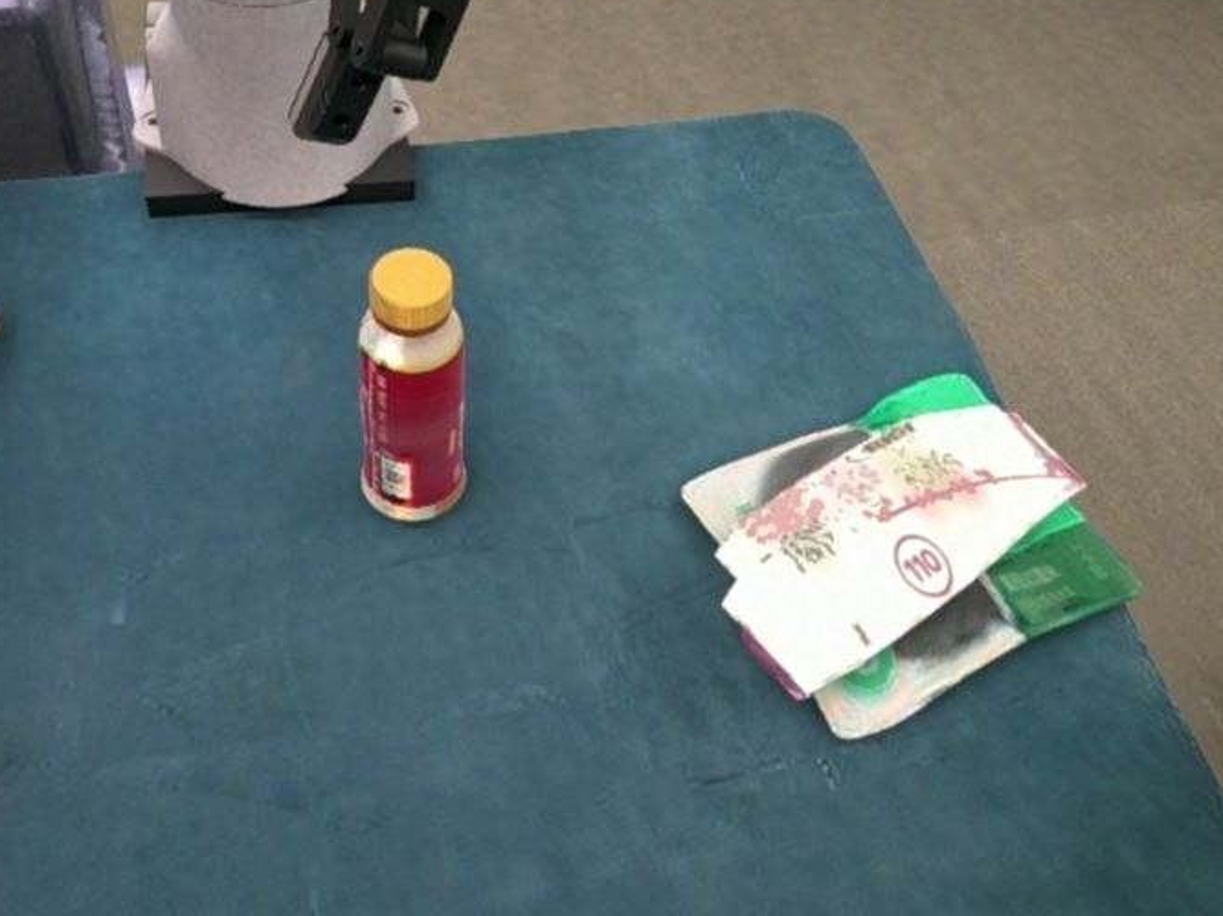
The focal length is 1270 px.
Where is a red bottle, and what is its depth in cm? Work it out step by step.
Location: (399, 375)
Edges: (361, 414), (464, 412)
Span in pixels = sqrt((464 - 361)**2 + (414 - 412)**2) = 103 px
Actual span ~ 5.2 cm
Distance = focal length * actual span / span in pixels = 1270 * 5.2 / 103 = 64.1 cm
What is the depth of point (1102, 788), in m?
0.65
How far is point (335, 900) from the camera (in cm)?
57.1
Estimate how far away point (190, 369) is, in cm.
74.7
